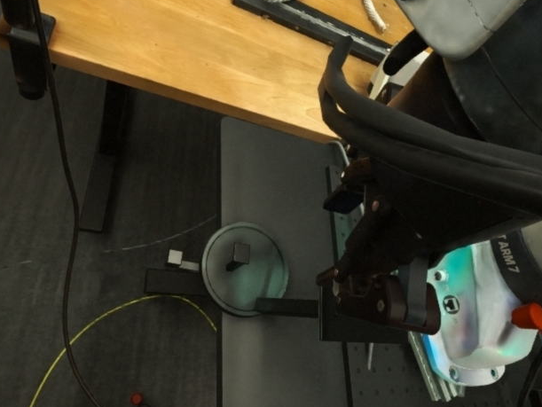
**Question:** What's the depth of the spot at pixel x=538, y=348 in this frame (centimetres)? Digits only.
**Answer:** 64.2

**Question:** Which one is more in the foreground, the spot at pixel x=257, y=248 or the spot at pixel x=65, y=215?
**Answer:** spot at pixel x=257, y=248

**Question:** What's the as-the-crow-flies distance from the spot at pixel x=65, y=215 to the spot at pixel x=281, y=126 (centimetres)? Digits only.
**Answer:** 79.7

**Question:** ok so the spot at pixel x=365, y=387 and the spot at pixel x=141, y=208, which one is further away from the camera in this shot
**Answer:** spot at pixel x=141, y=208

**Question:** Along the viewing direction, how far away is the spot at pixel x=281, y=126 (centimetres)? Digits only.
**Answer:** 59.1

